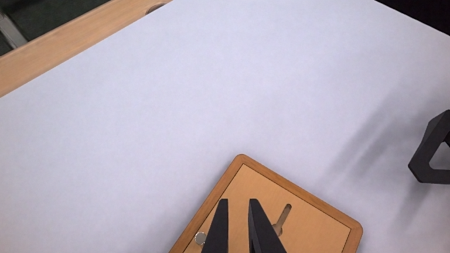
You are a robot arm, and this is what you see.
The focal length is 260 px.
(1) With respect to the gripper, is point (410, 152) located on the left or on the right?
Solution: I'd say right.
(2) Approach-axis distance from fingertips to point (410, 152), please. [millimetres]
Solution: 134 millimetres in the pointing direction.
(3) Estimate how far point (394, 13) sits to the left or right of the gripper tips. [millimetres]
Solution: Around 244 millimetres to the right.
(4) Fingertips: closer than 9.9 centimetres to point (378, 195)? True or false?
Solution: false
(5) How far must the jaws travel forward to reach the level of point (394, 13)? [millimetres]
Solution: Roughly 340 millimetres.
